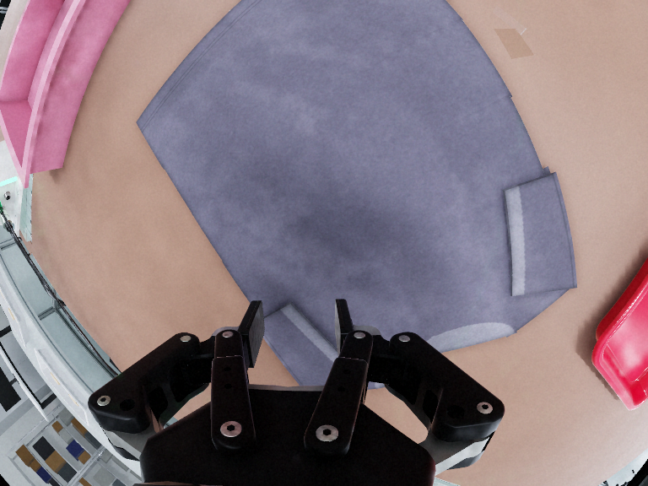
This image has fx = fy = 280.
Q: What distance separates the spot at pixel (167, 22) from the camera?
[A] 12 centimetres
[B] 21 centimetres
[C] 7 centimetres
A: [B]
Q: How distant is the spot at pixel (461, 207) from the spot at pixel (103, 168)?
[A] 69 centimetres
[B] 42 centimetres
A: [B]
Q: How far off is the spot at pixel (461, 207) from whoever took this picture?
[A] 32 centimetres
[B] 21 centimetres
[C] 14 centimetres
A: [B]
Q: Tell me how far into the scene the spot at pixel (103, 168) sits, measured from the camera.
[A] 15 centimetres
[B] 29 centimetres
A: [B]
Q: Next, the distance between the spot at pixel (407, 197) and the spot at pixel (109, 224).
[A] 23 centimetres
[B] 37 centimetres
A: [B]
Q: In this picture, how far from the camera is the spot at pixel (109, 224)?
[A] 31 centimetres
[B] 19 centimetres
A: [A]
